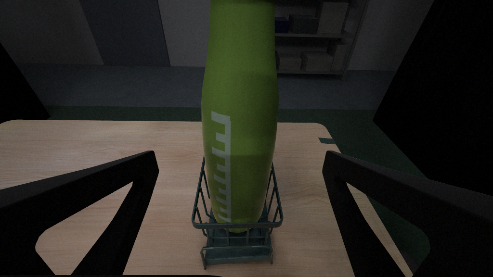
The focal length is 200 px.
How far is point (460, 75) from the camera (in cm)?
112.2
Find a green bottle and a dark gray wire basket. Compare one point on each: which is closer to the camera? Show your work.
Green bottle: at (224, 107), depth ≈ 14.5 cm
Dark gray wire basket: at (261, 245), depth ≈ 22.4 cm
Depths: 14.5 < 22.4
Answer: green bottle
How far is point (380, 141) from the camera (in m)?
1.618
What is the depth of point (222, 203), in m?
0.211
